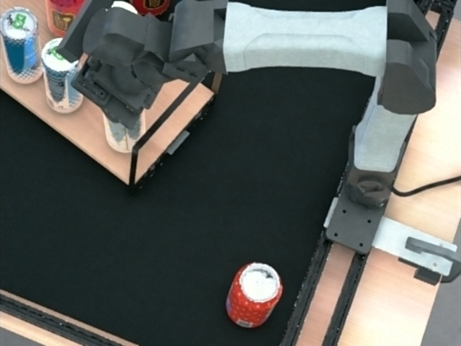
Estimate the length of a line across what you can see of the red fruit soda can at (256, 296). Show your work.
Physical span ≈ 6.3 cm
Opposite edges: (232, 284), (274, 305)
Span in the image = √((274 − 232)² + (305 − 284)²) = 47 px
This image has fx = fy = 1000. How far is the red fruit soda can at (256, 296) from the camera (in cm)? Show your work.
Depth = focal length × physical span ÷ span in the image = 1000 × 6.3 ÷ 47 = 134.0 cm
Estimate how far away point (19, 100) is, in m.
1.489
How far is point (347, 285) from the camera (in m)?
1.459
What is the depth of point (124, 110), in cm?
128.1
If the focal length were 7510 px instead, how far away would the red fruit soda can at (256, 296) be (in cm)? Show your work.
Depth = focal length × physical span ÷ span in the image = 7510 × 6.3 ÷ 47 = 1006.7 cm
